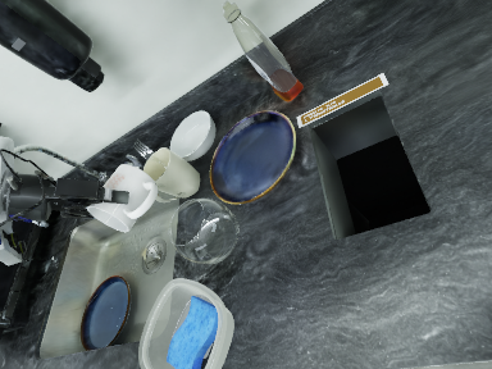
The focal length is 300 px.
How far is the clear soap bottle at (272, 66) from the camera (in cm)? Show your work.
Physical size ≈ 19.8 cm
Edges: (235, 19), (295, 96)
Size in the image = sqrt((295 - 235)^2 + (96 - 19)^2) = 98 px
Depth = focal length * physical size / size in the image = 300 * 19.8 / 98 = 60.6 cm
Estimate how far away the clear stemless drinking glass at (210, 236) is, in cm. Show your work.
Physical size ≈ 13.3 cm
Edges: (179, 206), (228, 254)
Size in the image = sqrt((228 - 179)^2 + (254 - 206)^2) = 69 px
Depth = focal length * physical size / size in the image = 300 * 13.3 / 69 = 57.8 cm
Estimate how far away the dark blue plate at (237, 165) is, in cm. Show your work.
Physical size ≈ 22.0 cm
Edges: (216, 194), (290, 120)
Size in the image = sqrt((290 - 216)^2 + (194 - 120)^2) = 105 px
Depth = focal length * physical size / size in the image = 300 * 22.0 / 105 = 62.9 cm
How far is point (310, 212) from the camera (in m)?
0.53
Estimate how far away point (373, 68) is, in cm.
58.5
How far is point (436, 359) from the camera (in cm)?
35.0
